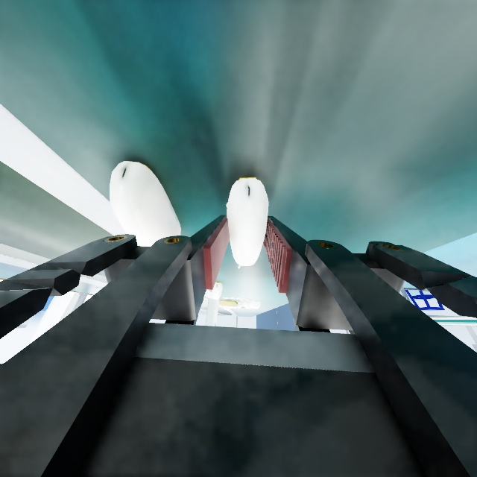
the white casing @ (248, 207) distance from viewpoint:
90mm
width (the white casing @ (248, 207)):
27mm
